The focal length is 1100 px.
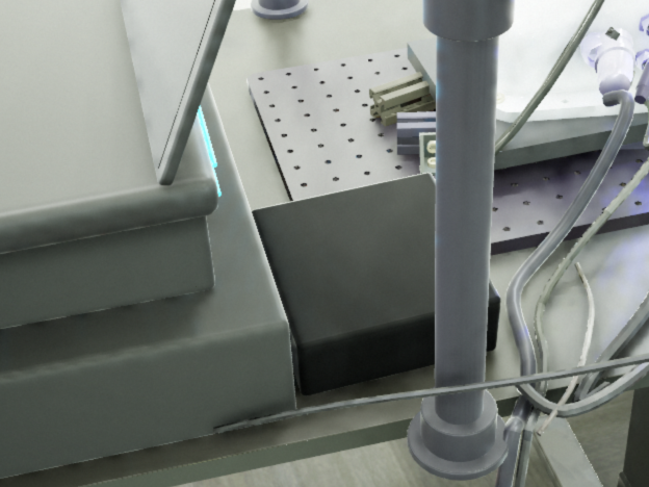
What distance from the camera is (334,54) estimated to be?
1.043 metres

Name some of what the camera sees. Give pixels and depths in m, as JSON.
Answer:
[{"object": "cord", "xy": [598, 399], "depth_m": 0.648}]

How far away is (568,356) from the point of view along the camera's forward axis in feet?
2.302

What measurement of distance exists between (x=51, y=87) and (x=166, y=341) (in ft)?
0.588

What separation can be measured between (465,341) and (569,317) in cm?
17.1

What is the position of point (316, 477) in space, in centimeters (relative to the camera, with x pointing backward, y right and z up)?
(-166.2, -1.2, -35.2)

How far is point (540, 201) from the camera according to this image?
81.8 centimetres

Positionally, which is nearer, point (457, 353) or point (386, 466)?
point (457, 353)

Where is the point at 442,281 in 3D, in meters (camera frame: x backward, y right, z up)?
(-0.565, 0.060, -0.019)

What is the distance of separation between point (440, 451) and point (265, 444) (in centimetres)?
10.5

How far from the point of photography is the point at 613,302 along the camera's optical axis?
0.740 meters

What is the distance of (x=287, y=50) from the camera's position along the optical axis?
3.464 ft

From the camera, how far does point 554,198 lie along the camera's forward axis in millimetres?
820

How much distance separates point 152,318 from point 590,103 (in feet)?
1.300

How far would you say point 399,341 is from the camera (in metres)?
0.673

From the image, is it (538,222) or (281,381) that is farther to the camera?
(538,222)

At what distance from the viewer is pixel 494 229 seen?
0.794 meters
